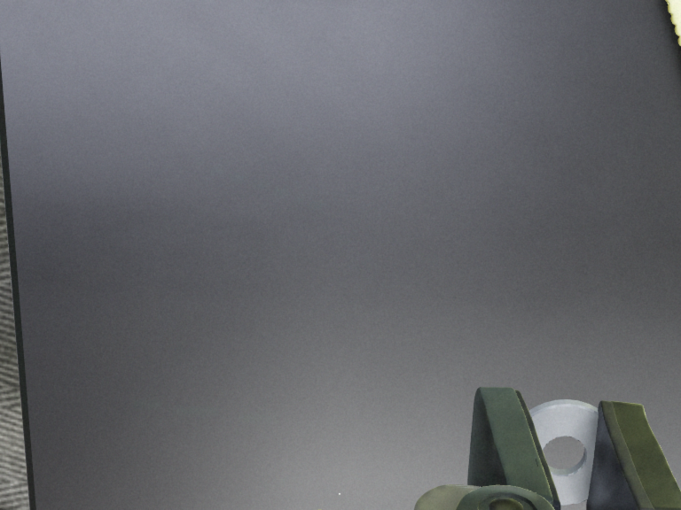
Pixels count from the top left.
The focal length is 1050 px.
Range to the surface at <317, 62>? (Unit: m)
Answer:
Approx. 0.257 meters.
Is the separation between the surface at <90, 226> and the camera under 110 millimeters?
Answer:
No.
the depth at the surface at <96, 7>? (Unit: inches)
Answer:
Approx. 10.2 inches.
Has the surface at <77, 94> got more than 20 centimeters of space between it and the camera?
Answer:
Yes.
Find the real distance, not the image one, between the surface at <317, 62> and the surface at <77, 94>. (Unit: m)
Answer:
Approx. 0.061 meters.
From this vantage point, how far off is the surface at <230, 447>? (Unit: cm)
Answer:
Approx. 29.0 centimeters.
